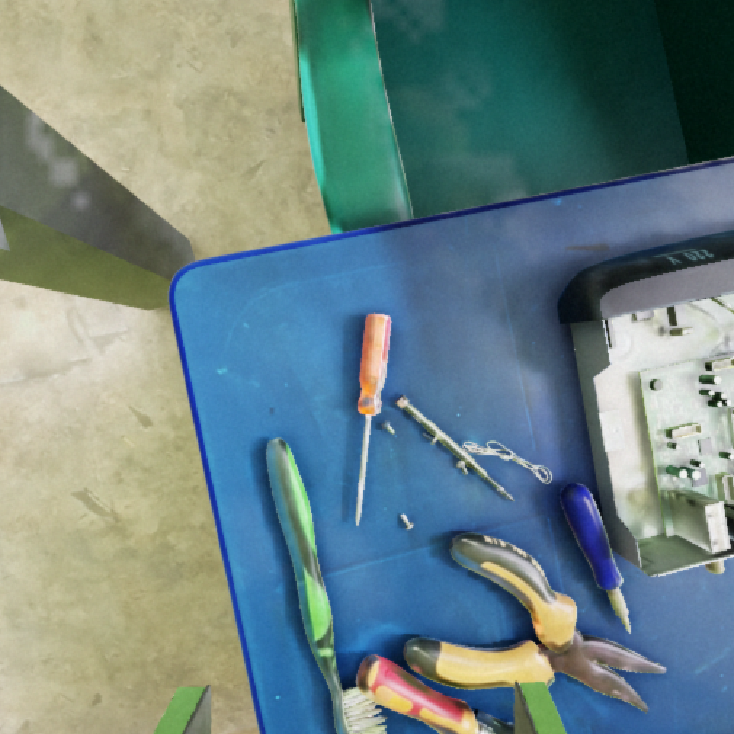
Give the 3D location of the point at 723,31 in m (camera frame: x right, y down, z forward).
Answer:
(0.389, -0.367, 0.506)

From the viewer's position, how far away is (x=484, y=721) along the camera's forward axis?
289 millimetres

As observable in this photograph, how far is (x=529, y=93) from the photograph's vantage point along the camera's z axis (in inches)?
21.97

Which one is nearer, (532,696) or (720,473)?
(532,696)

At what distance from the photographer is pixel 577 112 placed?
1.854 ft

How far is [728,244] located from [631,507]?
167 millimetres

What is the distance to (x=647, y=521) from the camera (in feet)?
0.981

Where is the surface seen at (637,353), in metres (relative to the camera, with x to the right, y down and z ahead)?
(0.171, -0.008, 0.294)

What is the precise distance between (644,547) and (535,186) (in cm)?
43.2

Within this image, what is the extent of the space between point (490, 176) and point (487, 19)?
0.600ft

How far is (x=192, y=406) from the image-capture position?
272mm

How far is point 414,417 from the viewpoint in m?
0.281

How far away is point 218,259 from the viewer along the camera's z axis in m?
0.269

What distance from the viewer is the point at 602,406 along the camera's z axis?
293 millimetres

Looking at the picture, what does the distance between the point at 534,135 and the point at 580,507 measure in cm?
46.7

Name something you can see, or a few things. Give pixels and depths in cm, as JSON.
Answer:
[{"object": "small orange handled screwdriver", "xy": [369, 372], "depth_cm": 26.6}, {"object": "blue handled screwdriver", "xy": [587, 539], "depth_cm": 28.2}, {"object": "slender pointed rod", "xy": [467, 457], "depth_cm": 28.3}]

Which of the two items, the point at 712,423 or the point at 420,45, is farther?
the point at 420,45

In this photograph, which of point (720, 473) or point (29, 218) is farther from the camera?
point (29, 218)
